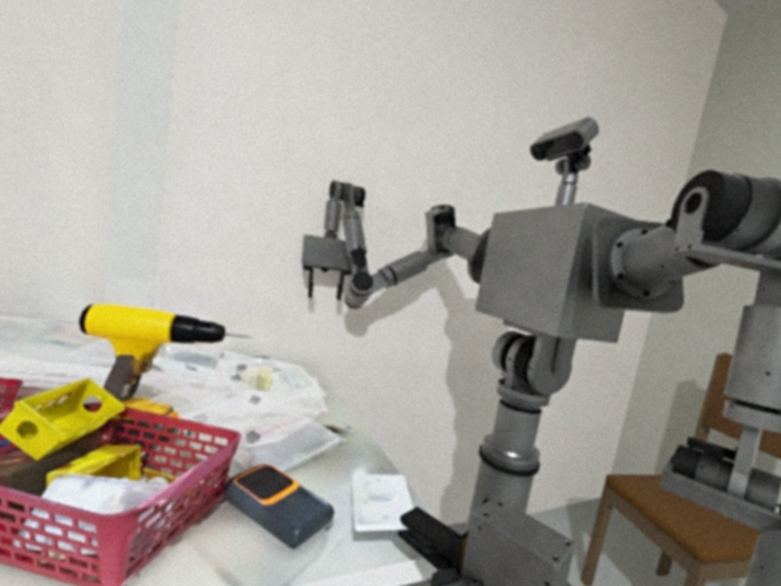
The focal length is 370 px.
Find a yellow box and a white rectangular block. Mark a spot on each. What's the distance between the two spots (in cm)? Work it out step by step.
Yellow box: pixel (53, 419), depth ~ 45.1 cm
White rectangular block: pixel (369, 496), depth ~ 45.9 cm
Difference across the image ~ 40.0 cm
Depth difference = 45.9 - 45.1 = 0.8 cm
Total distance = sqrt(difference across the image**2 + depth difference**2) = sqrt(40.0**2 + 0.8**2) = 40.0 cm
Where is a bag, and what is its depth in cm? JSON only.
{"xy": [288, 374], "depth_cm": 88.9}
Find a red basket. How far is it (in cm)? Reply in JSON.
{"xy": [106, 565], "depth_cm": 32.7}
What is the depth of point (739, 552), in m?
1.069
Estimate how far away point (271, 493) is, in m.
0.467
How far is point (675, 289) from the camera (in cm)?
61.4
